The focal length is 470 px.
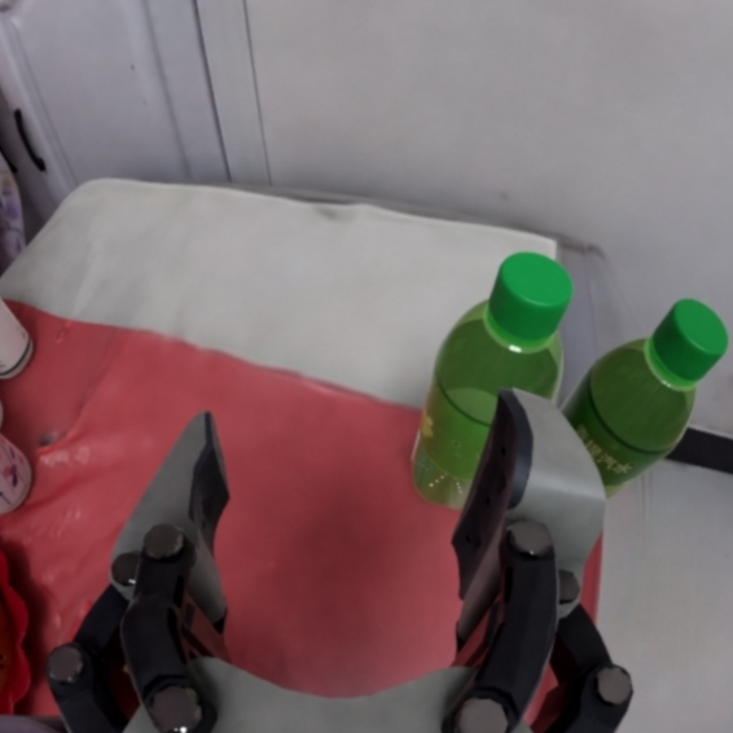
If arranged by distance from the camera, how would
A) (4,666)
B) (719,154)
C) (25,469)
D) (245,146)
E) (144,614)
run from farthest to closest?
1. (245,146)
2. (719,154)
3. (25,469)
4. (4,666)
5. (144,614)

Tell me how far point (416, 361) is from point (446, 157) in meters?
0.273

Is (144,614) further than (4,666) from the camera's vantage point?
No

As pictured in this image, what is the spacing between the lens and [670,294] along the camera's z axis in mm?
561

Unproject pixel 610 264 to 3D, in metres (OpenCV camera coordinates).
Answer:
(0.329, -0.139, 0.560)

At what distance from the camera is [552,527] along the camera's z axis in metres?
0.079

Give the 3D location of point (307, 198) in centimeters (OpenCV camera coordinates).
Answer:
(-6.9, -19.9, 52.4)

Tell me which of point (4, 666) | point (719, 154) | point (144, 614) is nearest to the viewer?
point (144, 614)

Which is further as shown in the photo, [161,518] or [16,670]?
[16,670]

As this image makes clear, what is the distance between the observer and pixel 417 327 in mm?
421

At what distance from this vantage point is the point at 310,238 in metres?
0.484

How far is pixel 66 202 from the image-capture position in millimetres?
555

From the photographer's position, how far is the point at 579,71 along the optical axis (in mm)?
375

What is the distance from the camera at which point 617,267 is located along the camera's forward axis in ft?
1.836

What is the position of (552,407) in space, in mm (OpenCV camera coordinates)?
(39, 8, 91)

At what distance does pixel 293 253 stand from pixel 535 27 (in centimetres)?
34.5

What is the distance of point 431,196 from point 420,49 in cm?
19.4

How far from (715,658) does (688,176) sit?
2.827 feet

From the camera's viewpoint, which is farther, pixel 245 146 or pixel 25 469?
pixel 245 146

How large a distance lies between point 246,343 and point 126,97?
16.91 inches

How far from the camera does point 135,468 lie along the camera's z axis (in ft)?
1.111

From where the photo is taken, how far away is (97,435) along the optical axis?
35.3cm

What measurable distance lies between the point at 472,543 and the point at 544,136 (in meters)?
0.482
